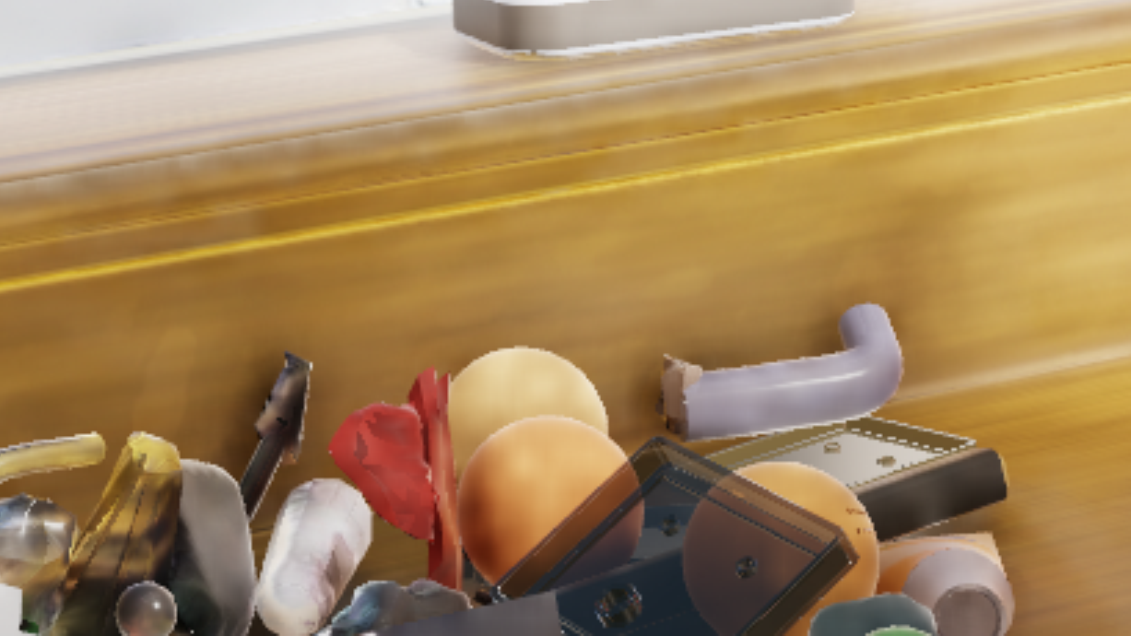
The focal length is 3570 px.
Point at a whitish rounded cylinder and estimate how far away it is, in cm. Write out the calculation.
Location: (300, 587)
Endpoints: (271, 538), (351, 577)
Size in the image = sqrt((351 - 271)**2 + (577 - 538)**2) = 89 px
True size ~ 1.9 cm
Distance from the camera = focal length * true size / size in the image = 3570 * 1.9 / 89 = 76.2 cm
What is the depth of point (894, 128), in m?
0.86
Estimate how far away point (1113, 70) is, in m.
0.88
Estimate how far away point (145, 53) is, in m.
0.89
